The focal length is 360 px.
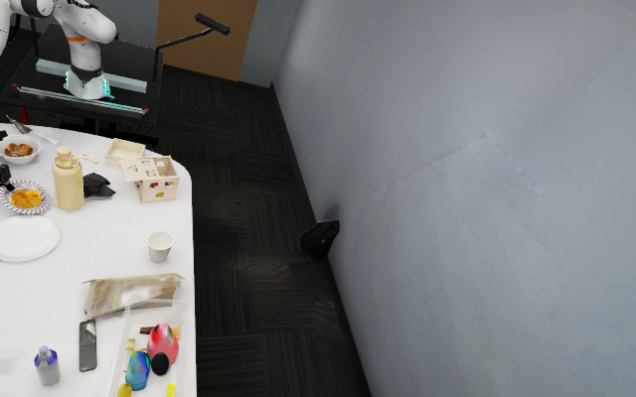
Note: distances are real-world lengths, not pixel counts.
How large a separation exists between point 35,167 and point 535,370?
2.024m

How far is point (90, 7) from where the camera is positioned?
1.369 metres

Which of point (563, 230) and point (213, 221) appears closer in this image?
point (563, 230)

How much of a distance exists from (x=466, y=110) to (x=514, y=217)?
532 mm

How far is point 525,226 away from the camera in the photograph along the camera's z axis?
1.291 m

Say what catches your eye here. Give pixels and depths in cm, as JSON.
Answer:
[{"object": "brown cardboard box", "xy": [144, 287], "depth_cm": 119.1}, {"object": "black phone", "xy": [84, 354], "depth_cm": 104.7}, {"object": "wooden shape sorter cube", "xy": [130, 175], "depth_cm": 142.2}, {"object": "white plate", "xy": [41, 235], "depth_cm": 125.5}, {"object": "tan water bottle", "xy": [71, 198], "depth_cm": 132.5}]

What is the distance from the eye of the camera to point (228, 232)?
2.576m

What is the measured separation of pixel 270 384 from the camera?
194.7 centimetres

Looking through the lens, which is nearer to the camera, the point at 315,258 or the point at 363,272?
the point at 363,272

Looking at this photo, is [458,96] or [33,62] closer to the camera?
[458,96]

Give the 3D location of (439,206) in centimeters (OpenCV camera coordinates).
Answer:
(57.1, 4.0, 167.6)

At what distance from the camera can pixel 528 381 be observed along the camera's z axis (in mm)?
1230

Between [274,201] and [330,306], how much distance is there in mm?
996

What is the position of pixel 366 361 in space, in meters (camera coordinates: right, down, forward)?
(0.281, 0.954, 2.084)

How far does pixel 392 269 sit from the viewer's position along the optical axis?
6.395ft

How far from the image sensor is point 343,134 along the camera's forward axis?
2.591m

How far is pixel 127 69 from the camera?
201.2cm

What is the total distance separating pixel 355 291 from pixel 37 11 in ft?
6.508
